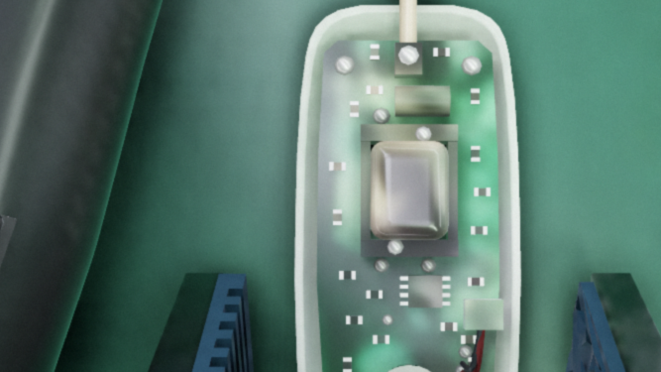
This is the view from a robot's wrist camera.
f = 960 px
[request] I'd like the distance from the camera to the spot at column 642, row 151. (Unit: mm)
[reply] around 159 mm
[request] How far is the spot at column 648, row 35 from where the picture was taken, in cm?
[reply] around 16.0 cm
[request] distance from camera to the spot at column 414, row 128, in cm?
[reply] around 14.6 cm
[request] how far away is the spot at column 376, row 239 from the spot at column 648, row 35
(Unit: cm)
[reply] around 5.8 cm
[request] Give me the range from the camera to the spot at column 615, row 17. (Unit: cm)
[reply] around 16.1 cm
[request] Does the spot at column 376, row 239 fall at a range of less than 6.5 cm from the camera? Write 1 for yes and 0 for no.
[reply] 0
